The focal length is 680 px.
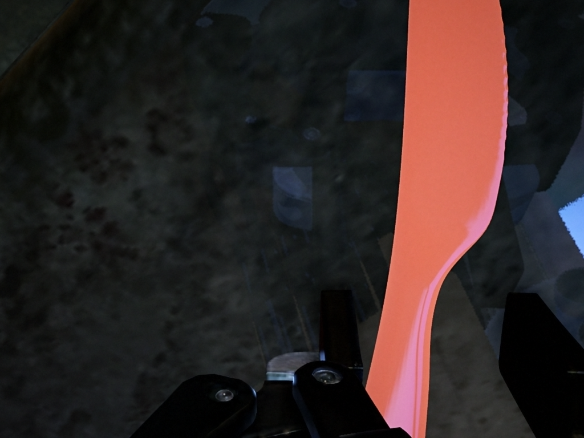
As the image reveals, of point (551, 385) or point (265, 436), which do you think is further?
point (551, 385)

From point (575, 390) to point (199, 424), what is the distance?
0.072 m

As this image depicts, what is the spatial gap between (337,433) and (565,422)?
5.4 centimetres

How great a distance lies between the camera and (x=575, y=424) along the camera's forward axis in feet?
0.423

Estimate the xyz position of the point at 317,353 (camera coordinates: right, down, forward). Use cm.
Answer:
(0.5, 2.8, 13.9)

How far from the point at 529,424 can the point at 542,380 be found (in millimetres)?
13

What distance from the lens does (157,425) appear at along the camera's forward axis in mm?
105

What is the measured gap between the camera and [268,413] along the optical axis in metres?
0.118

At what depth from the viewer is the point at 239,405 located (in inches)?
4.35

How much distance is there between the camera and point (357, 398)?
113 mm

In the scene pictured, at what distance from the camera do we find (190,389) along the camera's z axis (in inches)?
4.51

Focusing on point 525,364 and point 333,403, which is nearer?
point 333,403

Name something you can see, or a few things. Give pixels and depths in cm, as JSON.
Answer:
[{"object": "orange knife", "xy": [446, 119], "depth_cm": 13.8}]

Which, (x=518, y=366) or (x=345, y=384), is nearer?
(x=345, y=384)

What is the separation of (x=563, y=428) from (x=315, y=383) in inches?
2.06

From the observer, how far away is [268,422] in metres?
0.116

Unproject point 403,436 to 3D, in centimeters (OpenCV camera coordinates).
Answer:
(1.6, 3.1, 9.7)

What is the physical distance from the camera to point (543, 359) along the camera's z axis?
5.51 inches
